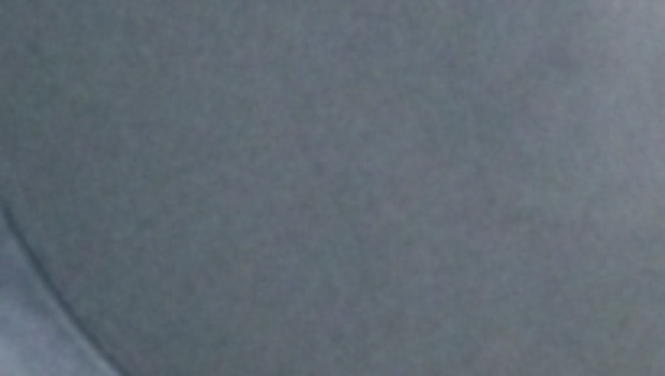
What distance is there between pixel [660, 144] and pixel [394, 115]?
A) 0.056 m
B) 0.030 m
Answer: B
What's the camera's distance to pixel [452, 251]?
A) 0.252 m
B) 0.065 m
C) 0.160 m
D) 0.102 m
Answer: C
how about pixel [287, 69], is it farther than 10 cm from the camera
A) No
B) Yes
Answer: B
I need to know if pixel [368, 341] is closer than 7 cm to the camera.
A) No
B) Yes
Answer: A
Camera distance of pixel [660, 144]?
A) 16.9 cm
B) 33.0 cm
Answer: A
